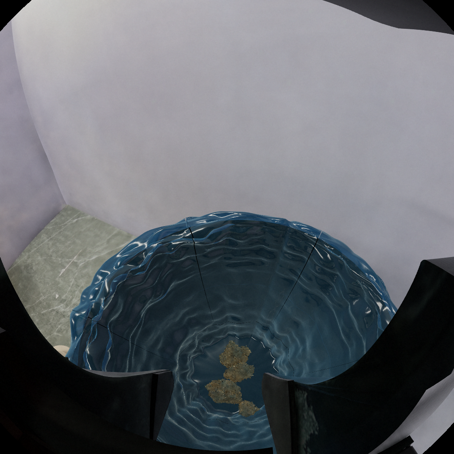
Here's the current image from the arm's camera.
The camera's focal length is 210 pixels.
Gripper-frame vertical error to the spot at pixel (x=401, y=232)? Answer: Up 6.1 centimetres.
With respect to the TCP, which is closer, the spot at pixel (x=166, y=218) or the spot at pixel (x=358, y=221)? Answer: The spot at pixel (x=358, y=221).
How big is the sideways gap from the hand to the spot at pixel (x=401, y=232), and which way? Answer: Right 23.8 centimetres.
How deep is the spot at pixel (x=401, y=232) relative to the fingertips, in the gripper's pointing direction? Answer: 11.8 centimetres.
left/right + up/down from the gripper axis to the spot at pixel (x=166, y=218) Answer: Left 12.0 centimetres / up 6.0 centimetres.
